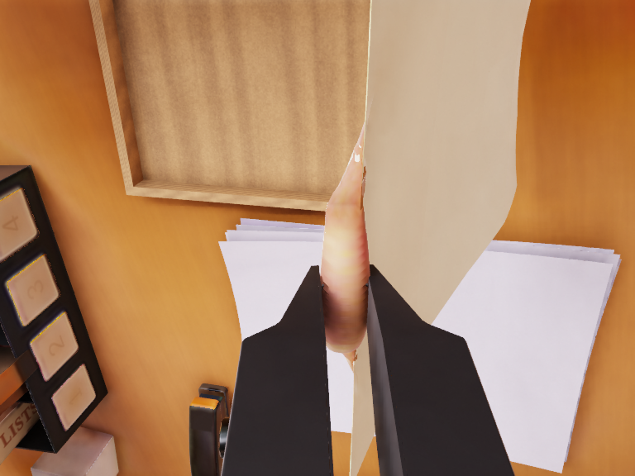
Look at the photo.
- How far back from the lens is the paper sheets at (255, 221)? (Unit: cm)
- Depth: 43.5 cm.
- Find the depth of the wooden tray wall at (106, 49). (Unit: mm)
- Around 382 mm.
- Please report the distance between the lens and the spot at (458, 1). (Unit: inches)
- Somewhere near 5.9 in.
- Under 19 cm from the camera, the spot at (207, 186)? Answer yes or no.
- no
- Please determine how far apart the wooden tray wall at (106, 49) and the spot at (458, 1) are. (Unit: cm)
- roughly 31.3 cm
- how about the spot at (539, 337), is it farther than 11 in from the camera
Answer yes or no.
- yes
